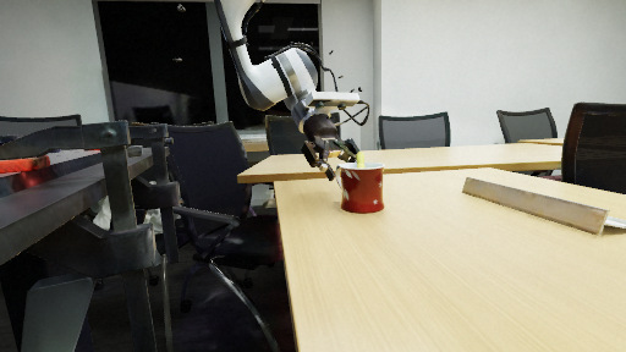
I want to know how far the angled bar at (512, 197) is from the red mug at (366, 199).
0.290m.
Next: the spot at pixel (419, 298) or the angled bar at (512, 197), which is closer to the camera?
The spot at pixel (419, 298).
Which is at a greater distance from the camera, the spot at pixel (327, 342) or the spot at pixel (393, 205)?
The spot at pixel (393, 205).
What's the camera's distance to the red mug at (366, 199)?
0.606m.
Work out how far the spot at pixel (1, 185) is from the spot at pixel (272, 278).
1.765m.
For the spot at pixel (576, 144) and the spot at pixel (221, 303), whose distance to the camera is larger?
The spot at pixel (221, 303).
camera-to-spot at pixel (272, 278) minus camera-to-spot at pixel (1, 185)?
1.657m.
